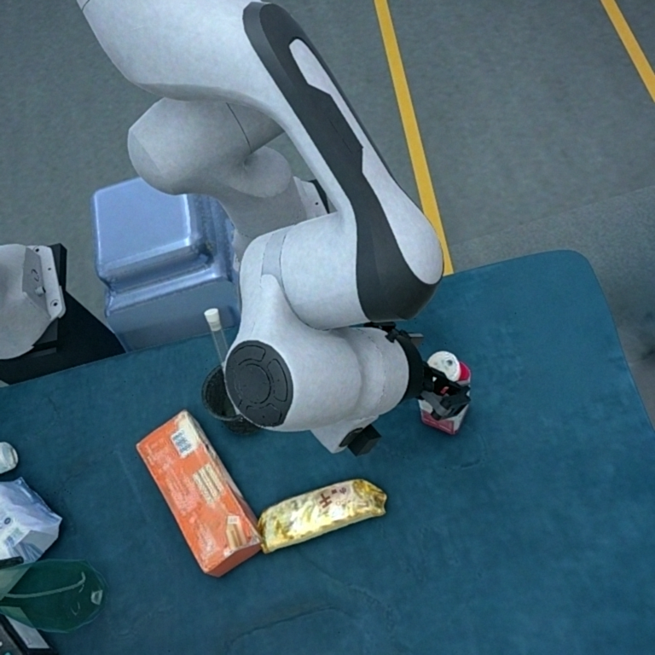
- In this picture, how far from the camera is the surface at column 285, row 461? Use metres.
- Close to 0.954m.
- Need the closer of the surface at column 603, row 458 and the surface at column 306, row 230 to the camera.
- The surface at column 306, row 230.
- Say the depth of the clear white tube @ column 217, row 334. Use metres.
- Roughly 0.903m from the viewpoint.
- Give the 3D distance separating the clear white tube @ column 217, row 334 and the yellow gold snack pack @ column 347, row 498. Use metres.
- 0.290m or so.
